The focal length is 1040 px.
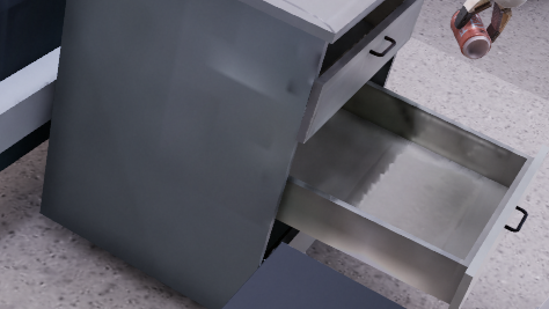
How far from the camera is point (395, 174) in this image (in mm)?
2500

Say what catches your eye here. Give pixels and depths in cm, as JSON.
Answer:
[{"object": "red soda can", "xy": [468, 37], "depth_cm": 209.9}]

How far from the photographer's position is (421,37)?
3930 mm

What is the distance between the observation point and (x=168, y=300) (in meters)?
2.519

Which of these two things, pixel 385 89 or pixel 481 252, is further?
pixel 385 89

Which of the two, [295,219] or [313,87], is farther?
[295,219]

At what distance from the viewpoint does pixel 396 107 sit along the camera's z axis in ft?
8.546

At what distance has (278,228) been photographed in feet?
8.631

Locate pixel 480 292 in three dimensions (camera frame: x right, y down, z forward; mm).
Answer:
(562, 377, 2812)

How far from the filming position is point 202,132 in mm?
2222

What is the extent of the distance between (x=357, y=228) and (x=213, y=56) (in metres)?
0.472

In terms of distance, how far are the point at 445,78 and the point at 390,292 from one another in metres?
1.221

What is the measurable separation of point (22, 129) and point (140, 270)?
440 mm

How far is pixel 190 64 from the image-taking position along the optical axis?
215.5 cm

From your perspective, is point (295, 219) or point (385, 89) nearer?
point (295, 219)

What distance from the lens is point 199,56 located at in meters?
2.134

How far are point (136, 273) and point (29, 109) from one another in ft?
1.618

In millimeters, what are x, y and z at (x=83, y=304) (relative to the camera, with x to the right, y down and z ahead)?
(-447, 354, 2445)
